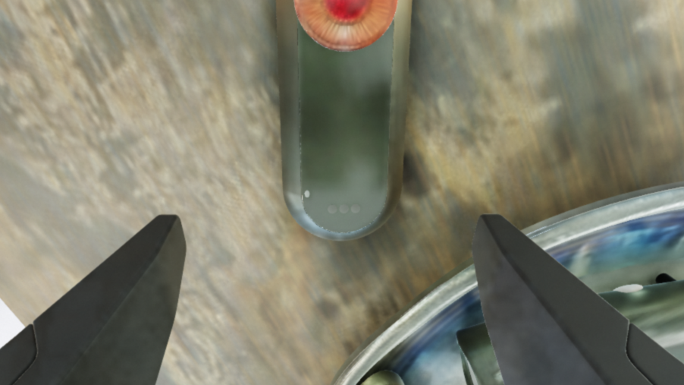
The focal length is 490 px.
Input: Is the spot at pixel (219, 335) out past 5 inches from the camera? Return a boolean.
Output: true
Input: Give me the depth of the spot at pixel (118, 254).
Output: 3.4 inches
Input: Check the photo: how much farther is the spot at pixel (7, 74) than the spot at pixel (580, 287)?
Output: 3.0 inches
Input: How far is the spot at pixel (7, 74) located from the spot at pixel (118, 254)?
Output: 4.4 inches
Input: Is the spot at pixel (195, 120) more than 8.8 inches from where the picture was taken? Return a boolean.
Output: false
